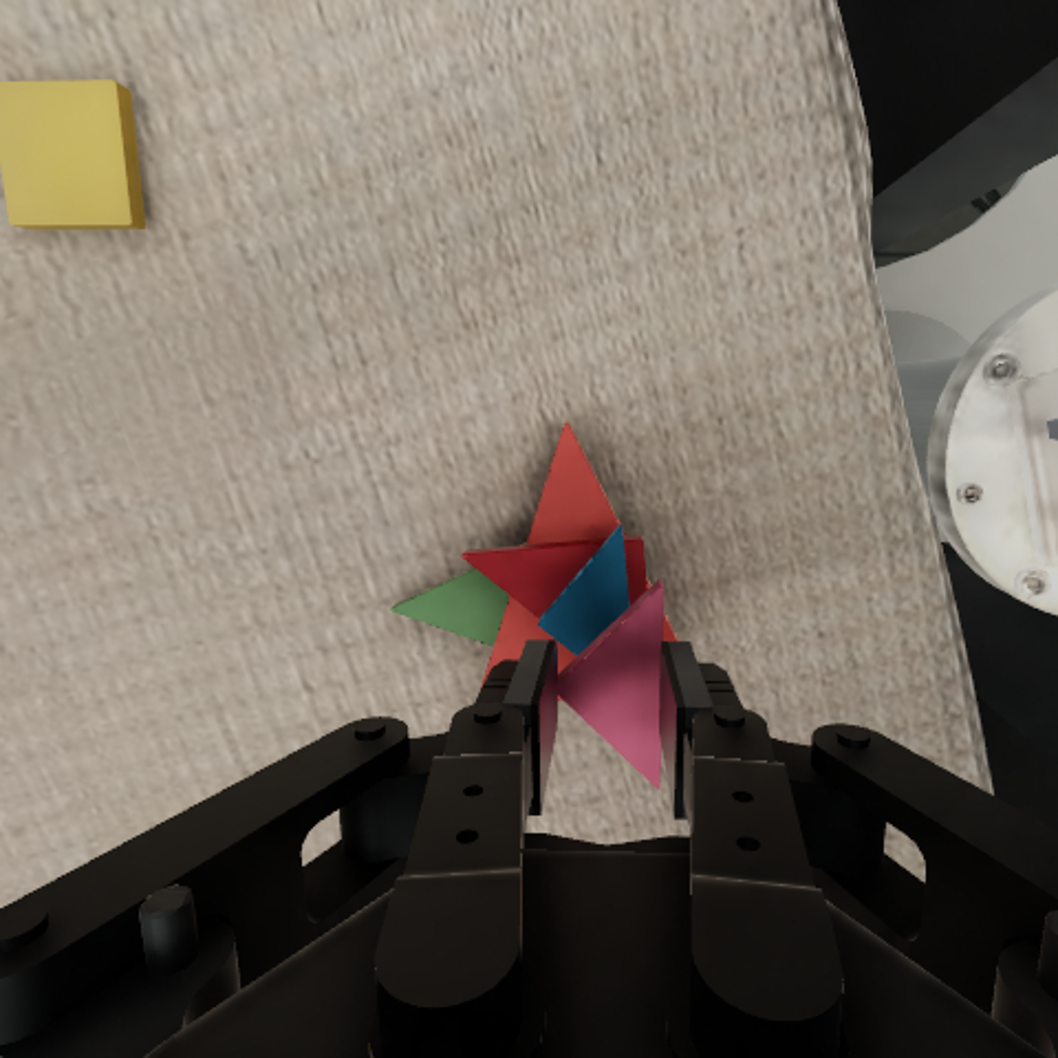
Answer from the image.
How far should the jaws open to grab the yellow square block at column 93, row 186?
3.7 centimetres
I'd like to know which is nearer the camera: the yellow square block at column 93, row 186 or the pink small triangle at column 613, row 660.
the pink small triangle
